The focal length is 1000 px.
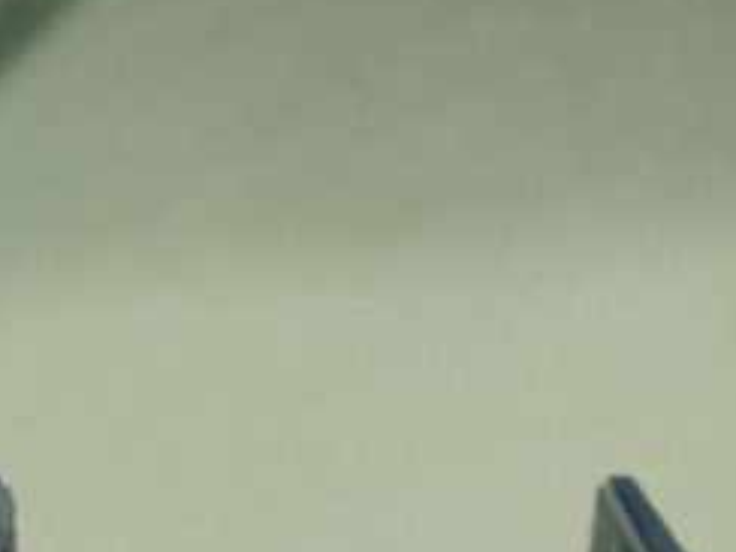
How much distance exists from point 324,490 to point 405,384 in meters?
0.106

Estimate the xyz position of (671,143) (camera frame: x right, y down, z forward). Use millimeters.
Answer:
(274, -123, 930)

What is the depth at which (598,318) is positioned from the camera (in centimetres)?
85.1

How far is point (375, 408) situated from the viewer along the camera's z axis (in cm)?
80.3

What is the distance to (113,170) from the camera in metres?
0.872

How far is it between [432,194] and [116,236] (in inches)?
10.99

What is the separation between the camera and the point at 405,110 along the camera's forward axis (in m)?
0.923

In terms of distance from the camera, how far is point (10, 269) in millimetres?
824

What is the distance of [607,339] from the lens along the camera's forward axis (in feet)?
2.770

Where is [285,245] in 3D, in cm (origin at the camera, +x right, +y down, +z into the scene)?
(-7.2, -2.7, 85.5)

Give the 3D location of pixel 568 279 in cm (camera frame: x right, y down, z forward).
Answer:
(16.7, 0.0, 86.4)

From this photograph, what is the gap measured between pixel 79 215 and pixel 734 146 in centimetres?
59.1

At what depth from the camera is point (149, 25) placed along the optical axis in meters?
0.942

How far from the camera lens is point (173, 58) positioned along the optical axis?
92.7 cm

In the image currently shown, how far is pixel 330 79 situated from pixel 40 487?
441mm

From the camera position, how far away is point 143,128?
0.893 meters
